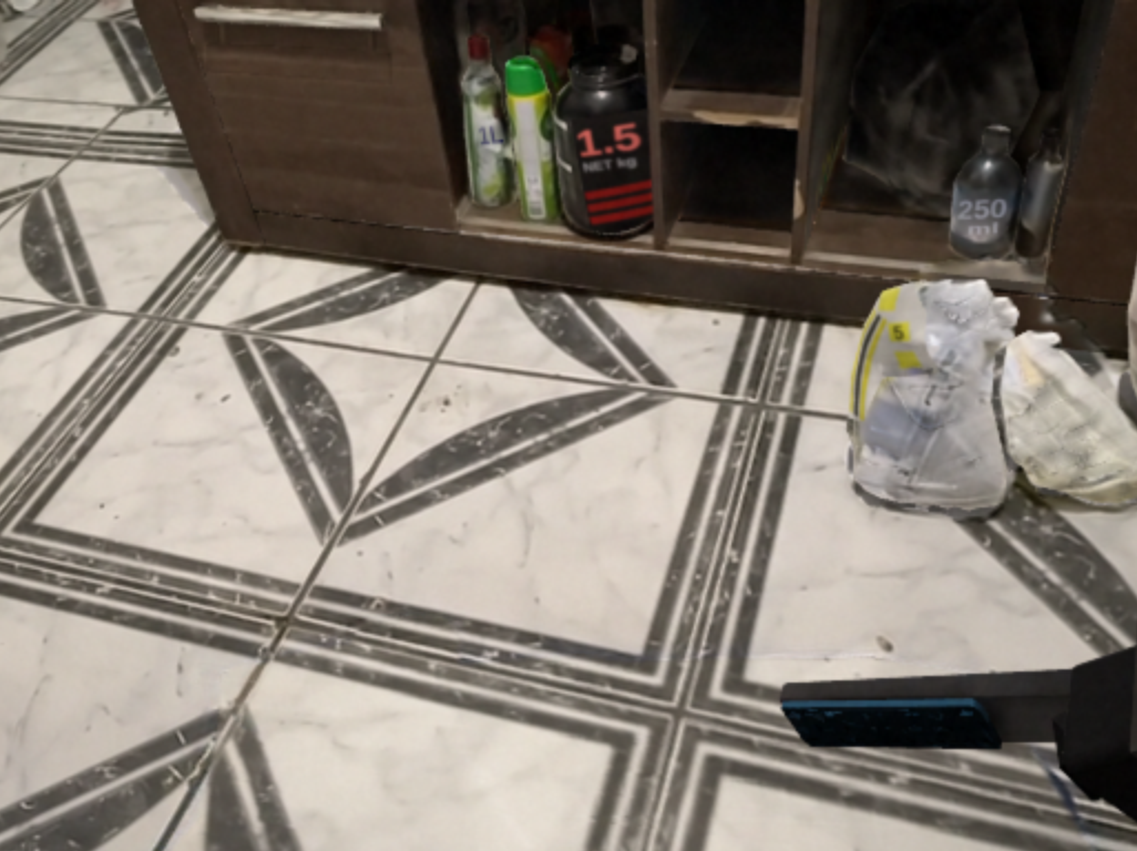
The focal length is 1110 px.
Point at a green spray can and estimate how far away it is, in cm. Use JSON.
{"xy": [530, 127], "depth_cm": 145.0}
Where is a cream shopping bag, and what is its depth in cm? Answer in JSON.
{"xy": [1091, 446], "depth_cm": 117.2}
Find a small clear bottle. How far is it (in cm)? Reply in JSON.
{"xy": [989, 236], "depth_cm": 133.2}
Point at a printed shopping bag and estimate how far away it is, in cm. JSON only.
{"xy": [929, 453], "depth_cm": 115.9}
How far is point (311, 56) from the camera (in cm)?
145.8
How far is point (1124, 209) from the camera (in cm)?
121.9
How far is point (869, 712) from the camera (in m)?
0.28
